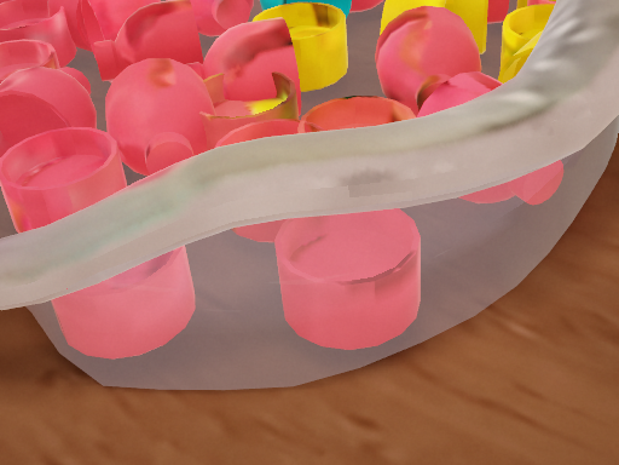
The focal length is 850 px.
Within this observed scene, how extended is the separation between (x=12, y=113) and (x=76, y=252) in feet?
0.293

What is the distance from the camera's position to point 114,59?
0.816ft

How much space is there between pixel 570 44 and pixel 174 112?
3.64 inches

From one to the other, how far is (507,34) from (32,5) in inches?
6.25

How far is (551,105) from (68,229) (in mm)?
98

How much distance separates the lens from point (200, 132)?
0.211 metres

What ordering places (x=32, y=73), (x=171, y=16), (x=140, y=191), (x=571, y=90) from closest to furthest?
(x=140, y=191), (x=571, y=90), (x=32, y=73), (x=171, y=16)

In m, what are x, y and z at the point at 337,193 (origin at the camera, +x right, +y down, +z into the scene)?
(0.005, -0.007, 0.157)

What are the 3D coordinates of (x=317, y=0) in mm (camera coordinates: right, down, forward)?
(3, -78, 286)

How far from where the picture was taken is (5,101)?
0.726 feet

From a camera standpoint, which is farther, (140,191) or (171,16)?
(171,16)

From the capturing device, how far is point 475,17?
0.252 metres

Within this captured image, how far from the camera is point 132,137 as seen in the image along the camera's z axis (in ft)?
0.679

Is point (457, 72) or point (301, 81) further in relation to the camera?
point (301, 81)

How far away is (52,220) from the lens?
192mm

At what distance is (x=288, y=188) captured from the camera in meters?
0.155

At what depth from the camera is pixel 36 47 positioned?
0.256 m
